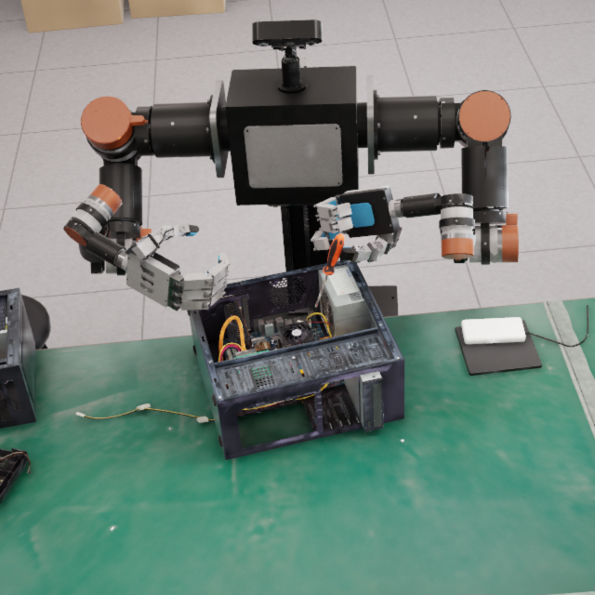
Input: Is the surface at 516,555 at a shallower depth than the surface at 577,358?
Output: yes
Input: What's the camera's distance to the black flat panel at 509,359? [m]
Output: 2.56 m
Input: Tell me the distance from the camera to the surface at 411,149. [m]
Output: 2.63 m
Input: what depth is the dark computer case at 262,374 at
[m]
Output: 2.34 m
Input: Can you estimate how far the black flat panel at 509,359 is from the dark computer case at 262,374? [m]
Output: 0.61 m
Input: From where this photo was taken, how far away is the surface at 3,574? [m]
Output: 2.18 m
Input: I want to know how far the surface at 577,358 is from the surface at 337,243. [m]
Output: 0.65 m
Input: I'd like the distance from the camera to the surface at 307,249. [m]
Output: 3.13 m
